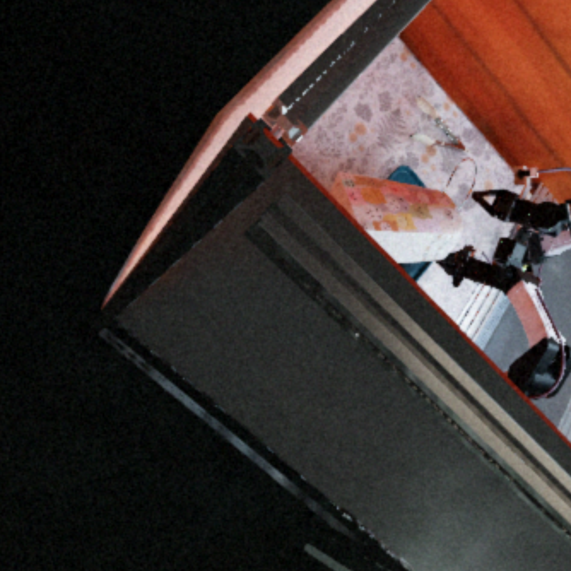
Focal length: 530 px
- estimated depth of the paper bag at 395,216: 4 feet.
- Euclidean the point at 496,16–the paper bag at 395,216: 2 feet.
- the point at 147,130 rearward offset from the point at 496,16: 2 feet.
